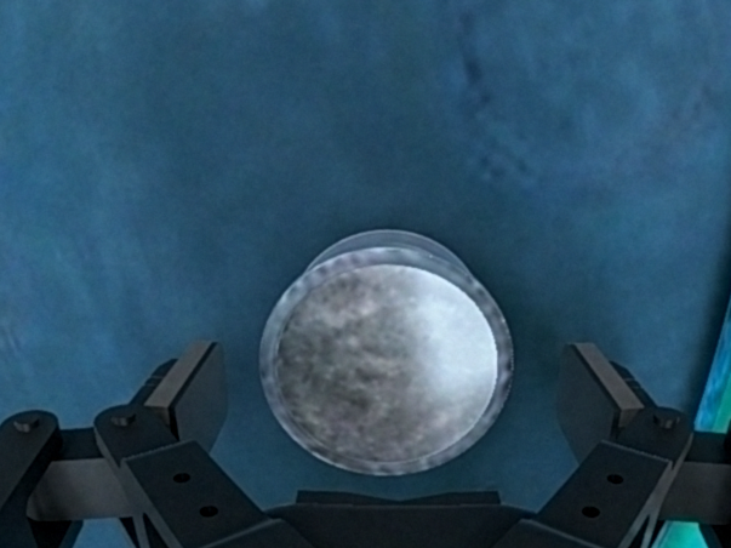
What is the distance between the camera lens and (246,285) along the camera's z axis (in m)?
0.169

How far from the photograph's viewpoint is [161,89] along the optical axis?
0.504 feet

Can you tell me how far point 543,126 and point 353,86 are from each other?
0.171ft

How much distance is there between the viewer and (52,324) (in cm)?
17.6

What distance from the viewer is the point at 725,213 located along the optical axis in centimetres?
15.7

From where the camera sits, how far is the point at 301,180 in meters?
0.160

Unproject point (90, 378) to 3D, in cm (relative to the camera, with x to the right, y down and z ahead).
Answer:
(-9.0, 3.6, 18.1)

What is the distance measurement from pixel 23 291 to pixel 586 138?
17.8 centimetres

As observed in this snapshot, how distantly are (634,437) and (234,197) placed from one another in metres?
0.118

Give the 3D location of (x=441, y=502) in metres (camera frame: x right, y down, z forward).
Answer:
(0.012, 0.035, 0.086)

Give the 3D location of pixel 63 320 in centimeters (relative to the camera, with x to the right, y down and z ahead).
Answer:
(-9.7, 1.6, 17.6)

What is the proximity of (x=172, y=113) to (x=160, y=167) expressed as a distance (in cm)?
1.6

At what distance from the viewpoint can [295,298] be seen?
0.446 feet

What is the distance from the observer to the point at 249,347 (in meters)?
0.175

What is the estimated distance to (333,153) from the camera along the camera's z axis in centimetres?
15.7

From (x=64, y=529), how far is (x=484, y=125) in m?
0.137

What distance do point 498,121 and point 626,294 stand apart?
0.208ft

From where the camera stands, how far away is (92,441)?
0.103 meters
